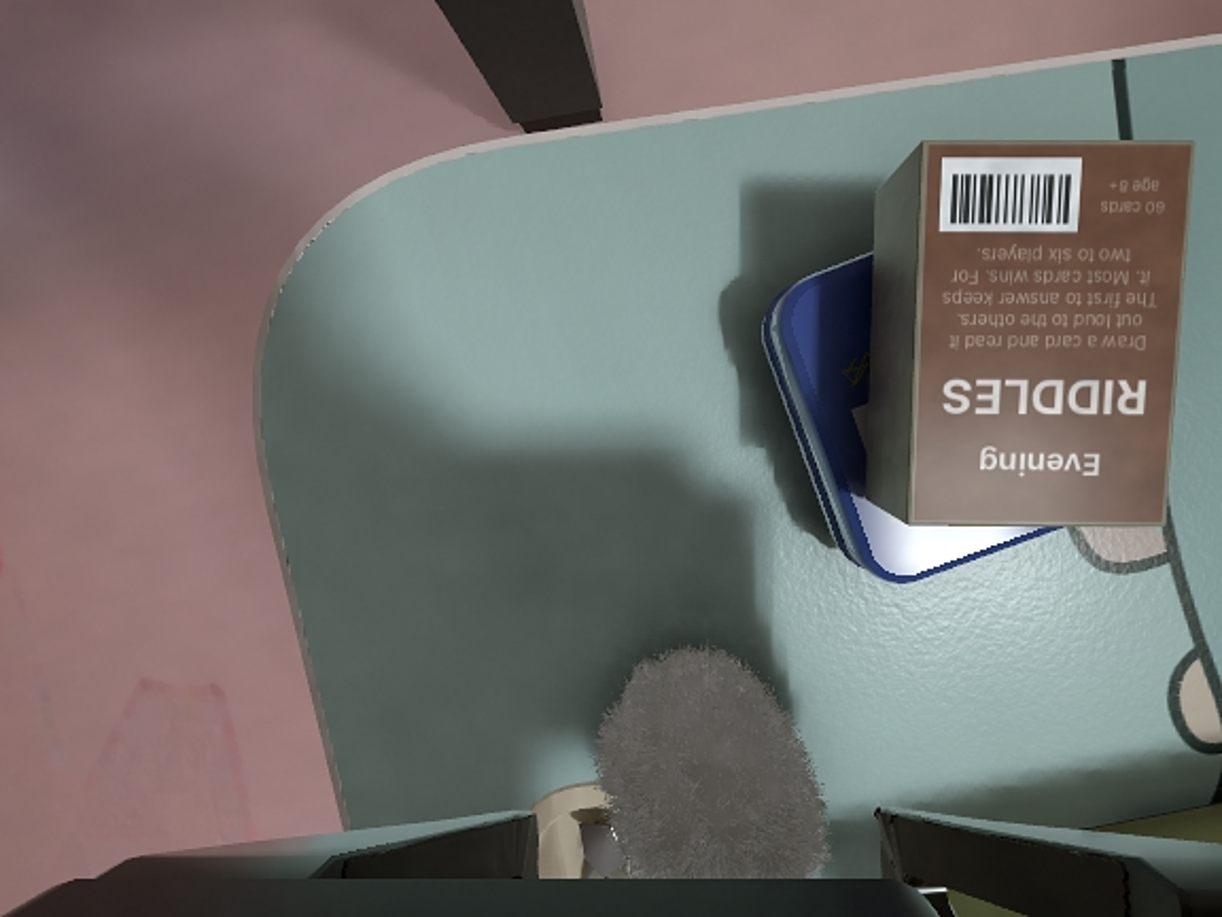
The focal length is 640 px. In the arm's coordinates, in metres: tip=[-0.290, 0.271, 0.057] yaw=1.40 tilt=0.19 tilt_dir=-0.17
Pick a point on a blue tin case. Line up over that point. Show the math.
Blue tin case: pixel (805, 442)
Going straight down, the gripper lands at: (704, 747)
Error right in the picture ≈ 0.021 m
Error up in the picture ≈ 0.073 m
Picture right, in the arm's axes = (cos(yaw), sin(yaw)) = (cos(1.40), sin(1.40)) = (0.170, 0.985)
Picture up, in the arm's axes = (-sin(yaw), cos(yaw)) = (-0.985, 0.170)
Move = error right × picture right + error up × picture up = 0.021 × (0.170, 0.985) + 0.073 × (-0.985, 0.170) = (-0.068, 0.033) m
New position = tip + move = (-0.290, 0.271) + (-0.068, 0.033) = (-0.358, 0.304) m
Distance to move = √((-0.068)² + 0.033²) = 0.076 m
Lined up to begin with (within 0.02 m)? 0.076 ≥ 0.02, so no
